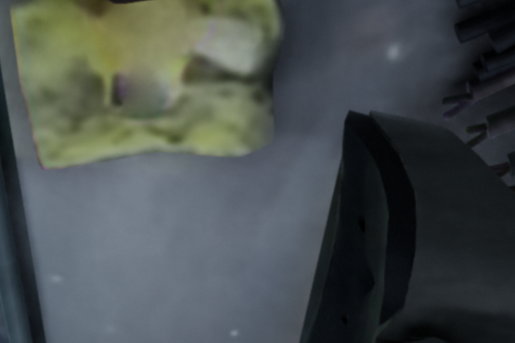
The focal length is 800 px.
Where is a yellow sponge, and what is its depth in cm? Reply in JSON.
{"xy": [206, 57], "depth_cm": 13.0}
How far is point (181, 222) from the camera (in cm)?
17.2
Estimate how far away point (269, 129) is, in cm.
14.2
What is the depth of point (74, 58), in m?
0.130
